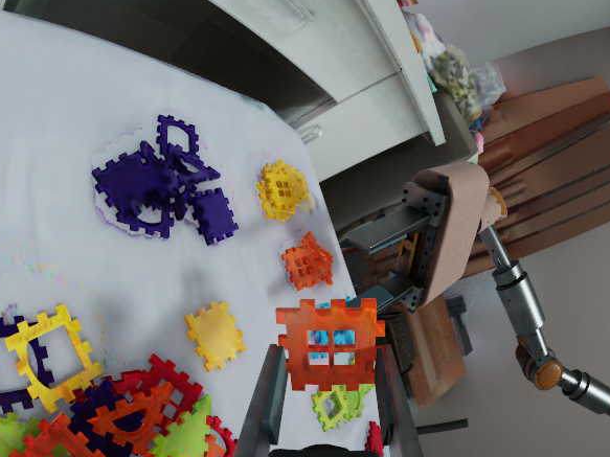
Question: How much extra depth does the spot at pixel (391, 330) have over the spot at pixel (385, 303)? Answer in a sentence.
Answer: How much farther the spot at pixel (391, 330) is than the spot at pixel (385, 303) from the camera: 0.87m.

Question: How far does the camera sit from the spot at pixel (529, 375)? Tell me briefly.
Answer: The scene depth at the spot at pixel (529, 375) is 0.36m.

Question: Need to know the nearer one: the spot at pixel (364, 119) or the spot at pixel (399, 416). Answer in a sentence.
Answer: Depth-wise, of the spot at pixel (364, 119) and the spot at pixel (399, 416), the nearer is the spot at pixel (399, 416).

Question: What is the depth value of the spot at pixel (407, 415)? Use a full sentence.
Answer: The camera's distance to the spot at pixel (407, 415) comes out to 0.09m.

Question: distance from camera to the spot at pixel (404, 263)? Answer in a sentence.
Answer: Relative to the camera, the spot at pixel (404, 263) sits at a depth of 0.27m.

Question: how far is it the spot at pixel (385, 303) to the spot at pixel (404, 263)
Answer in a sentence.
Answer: Between the spot at pixel (385, 303) and the spot at pixel (404, 263), the distance is 0.06m.

